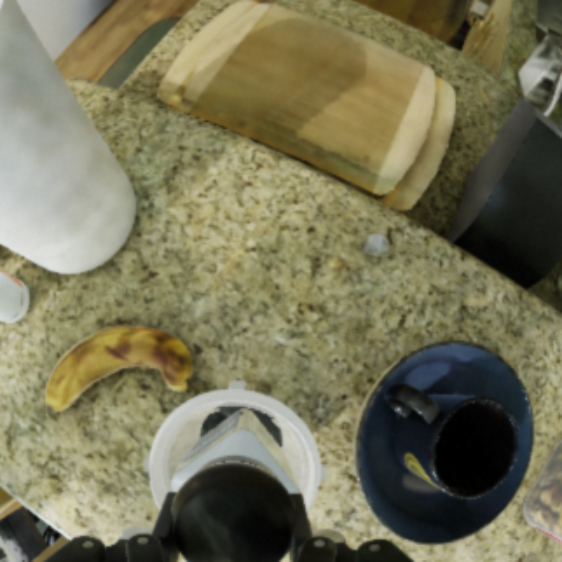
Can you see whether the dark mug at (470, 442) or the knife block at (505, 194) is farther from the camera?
The knife block.
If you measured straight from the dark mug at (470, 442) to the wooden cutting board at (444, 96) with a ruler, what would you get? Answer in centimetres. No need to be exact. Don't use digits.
Fifty-three centimetres.
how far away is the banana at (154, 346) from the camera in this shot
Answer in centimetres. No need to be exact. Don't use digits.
Thirty-four centimetres.
